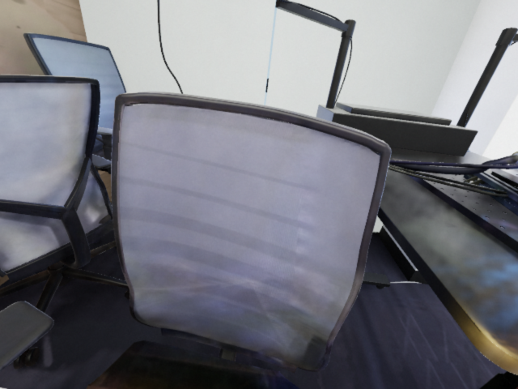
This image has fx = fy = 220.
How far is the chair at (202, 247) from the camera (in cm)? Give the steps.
Physical size ≈ 43.5 cm
Endpoints: (115, 239), (365, 263)
Apparent size = √((365 - 115)² + (263 - 239)²) = 251 px
Depth = focal length × physical size / apparent size = 220 × 43.5 / 251 = 38.1 cm
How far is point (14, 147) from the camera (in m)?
0.619
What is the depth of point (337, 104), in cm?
94.3
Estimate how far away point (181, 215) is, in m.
0.401
